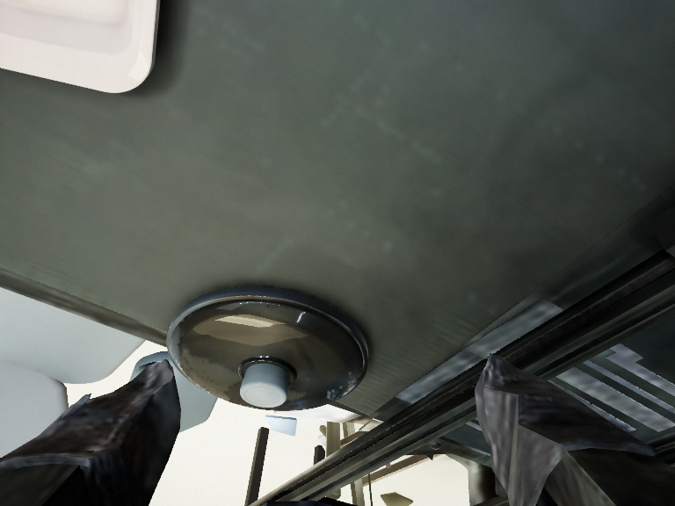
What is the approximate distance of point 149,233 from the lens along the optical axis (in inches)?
8.69

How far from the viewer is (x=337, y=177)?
7.60 inches

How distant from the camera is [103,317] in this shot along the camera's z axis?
0.889 ft

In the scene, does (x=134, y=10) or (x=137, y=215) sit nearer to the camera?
(x=134, y=10)

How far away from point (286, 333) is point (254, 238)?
2.23 inches

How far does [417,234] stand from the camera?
212 mm

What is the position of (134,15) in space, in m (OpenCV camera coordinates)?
(-0.062, -0.073, 0.140)

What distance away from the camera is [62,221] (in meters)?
0.218

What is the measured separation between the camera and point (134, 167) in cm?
19.5

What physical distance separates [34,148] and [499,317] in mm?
237

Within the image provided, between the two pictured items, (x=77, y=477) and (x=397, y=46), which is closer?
(x=77, y=477)

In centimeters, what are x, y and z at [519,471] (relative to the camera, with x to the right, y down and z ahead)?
(2.9, 3.4, 7.2)

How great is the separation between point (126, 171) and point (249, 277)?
0.078 metres

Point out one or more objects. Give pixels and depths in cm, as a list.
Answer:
- large black pot lid (240, 368): 26.4 cm

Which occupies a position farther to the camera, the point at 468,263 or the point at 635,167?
the point at 468,263

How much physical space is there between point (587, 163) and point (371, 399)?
0.208 metres

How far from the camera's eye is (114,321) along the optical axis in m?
0.273

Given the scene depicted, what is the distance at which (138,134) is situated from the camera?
7.24 inches
